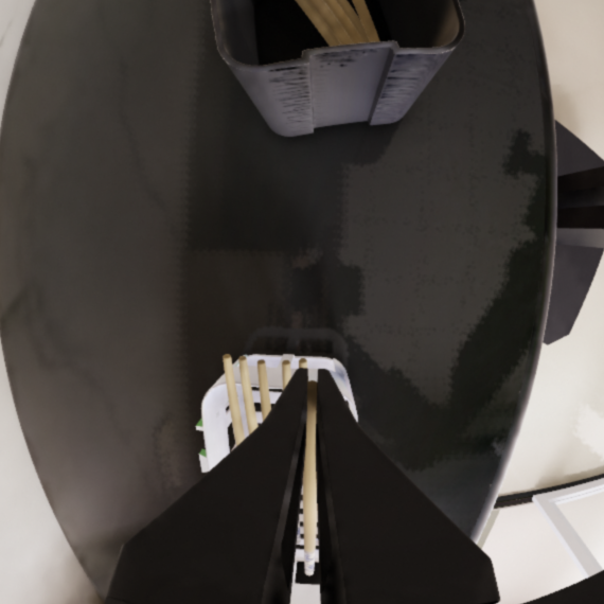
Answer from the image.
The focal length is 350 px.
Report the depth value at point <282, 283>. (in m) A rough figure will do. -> 0.25
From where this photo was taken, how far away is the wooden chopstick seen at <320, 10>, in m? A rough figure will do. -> 0.15
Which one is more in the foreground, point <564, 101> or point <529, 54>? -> point <529, 54>
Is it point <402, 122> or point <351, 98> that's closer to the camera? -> point <351, 98>
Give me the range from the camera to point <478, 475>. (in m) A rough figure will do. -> 0.27
